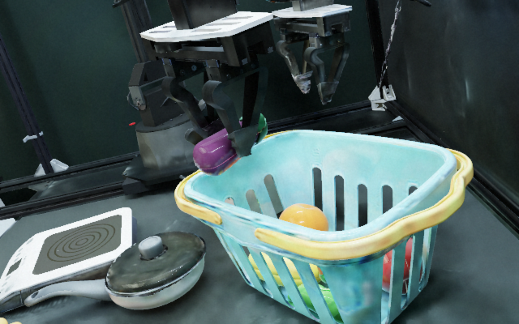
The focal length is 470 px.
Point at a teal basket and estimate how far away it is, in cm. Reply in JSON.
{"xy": [345, 272], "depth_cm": 35.9}
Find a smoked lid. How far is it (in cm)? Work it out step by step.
Pixel: (127, 278)
Edge pixels: (106, 286), (202, 238)
Apparent size = √((202 − 106)² + (286 − 238)²) = 107 px
True size ≈ 11.8 cm
Distance = focal length × true size ÷ apparent size = 470 × 11.8 ÷ 107 = 51.8 cm
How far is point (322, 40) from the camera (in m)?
0.561
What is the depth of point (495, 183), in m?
0.596
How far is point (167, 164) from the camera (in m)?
0.840
